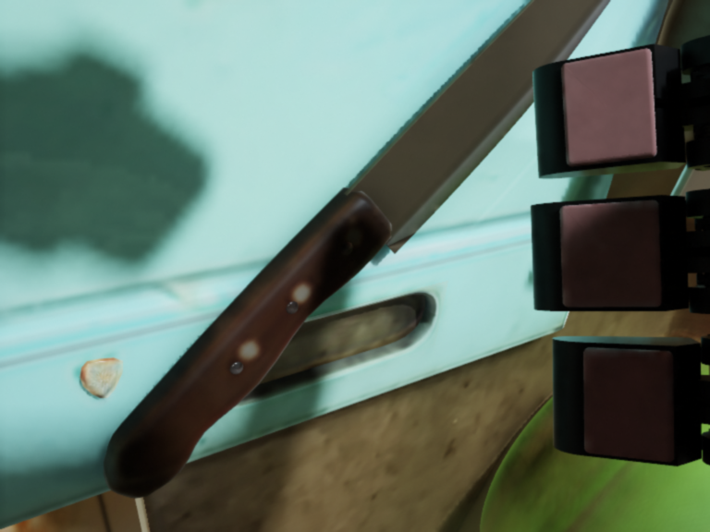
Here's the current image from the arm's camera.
the surface at (408,378) distance from viewpoint = 28.9 cm.
the small scrap at (105,378) camera depth = 19.6 cm.
the surface at (67,318) depth from viewpoint = 18.2 cm.
estimated depth of the brown handled knife at (354,221) = 20.6 cm.
the surface at (224,231) z distance from camera = 19.8 cm.
